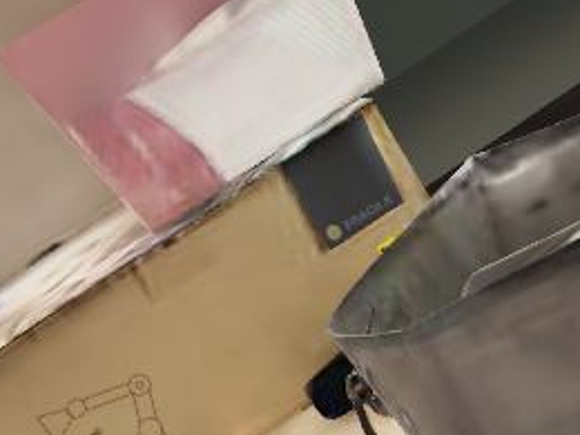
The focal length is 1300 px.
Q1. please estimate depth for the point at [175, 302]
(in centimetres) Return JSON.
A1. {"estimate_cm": 185}

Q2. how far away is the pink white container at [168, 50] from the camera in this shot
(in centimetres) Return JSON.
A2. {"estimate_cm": 187}

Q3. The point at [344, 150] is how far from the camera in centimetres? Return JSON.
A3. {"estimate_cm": 189}

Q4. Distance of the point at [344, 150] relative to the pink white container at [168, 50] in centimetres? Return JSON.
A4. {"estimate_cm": 29}

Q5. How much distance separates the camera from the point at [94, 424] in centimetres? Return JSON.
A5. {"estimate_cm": 184}

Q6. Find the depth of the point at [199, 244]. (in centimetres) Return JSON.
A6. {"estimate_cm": 185}

